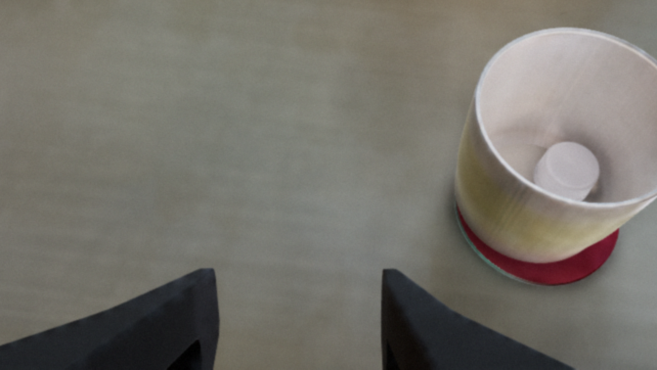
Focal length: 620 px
For the fingers to point straight at point 554,40, how much horizontal and vertical travel is needed (cm)?

10.8 cm to the right, then 1.4 cm up.

How much left-right adjustment before the fingers are lined up with point 625,73 (cm)?

14.3 cm to the right.

fingers to point 598,227 how far
Answer in cm.

Roughly 18.7 cm.

Estimate depth: point 625,73. Answer in cm.

Roughly 29.6 cm.

Distance the end effector must still advance to draw even with point 554,40 (cm)?

Roughly 19.2 cm.

